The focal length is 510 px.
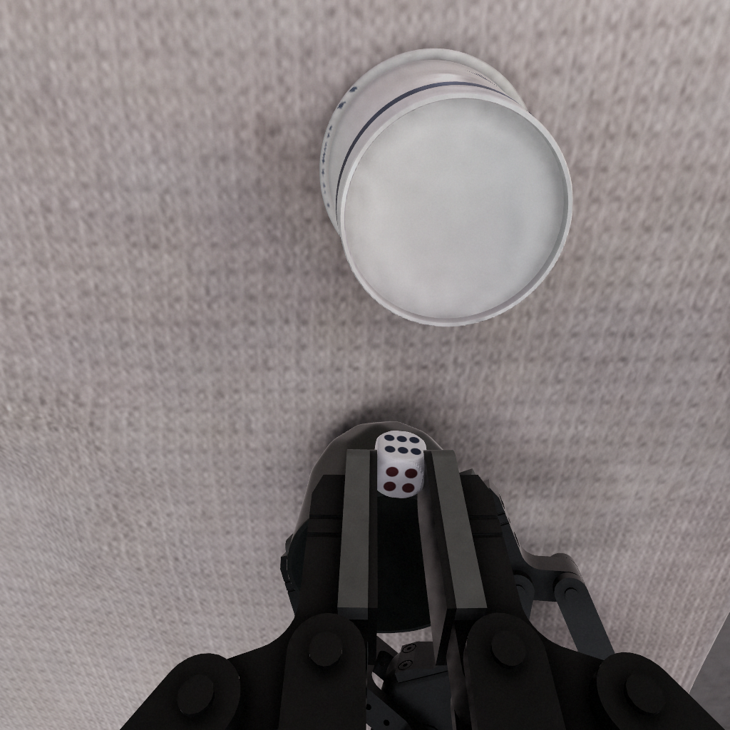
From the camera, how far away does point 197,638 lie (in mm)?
322

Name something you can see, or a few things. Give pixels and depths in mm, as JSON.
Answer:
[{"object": "white die", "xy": [403, 468], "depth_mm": 110}]

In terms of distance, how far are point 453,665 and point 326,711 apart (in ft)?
0.085

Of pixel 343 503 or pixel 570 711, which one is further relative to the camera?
pixel 343 503

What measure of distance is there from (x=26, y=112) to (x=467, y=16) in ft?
0.525

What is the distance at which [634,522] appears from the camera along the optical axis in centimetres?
26.6

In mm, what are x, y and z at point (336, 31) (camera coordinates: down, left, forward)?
(-113, 10, 173)

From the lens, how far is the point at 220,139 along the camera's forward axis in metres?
0.188

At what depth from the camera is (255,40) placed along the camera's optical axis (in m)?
0.175

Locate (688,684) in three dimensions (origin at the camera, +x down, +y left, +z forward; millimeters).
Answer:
(205, -207, 328)

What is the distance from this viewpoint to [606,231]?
201mm

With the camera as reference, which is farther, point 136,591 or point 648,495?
point 136,591

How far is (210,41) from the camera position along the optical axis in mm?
175

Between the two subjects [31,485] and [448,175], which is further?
[31,485]

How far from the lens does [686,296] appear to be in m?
0.211

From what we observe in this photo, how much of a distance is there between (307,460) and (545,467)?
0.388 feet

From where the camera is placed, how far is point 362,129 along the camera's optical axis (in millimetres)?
122

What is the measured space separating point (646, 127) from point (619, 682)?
7.18 inches
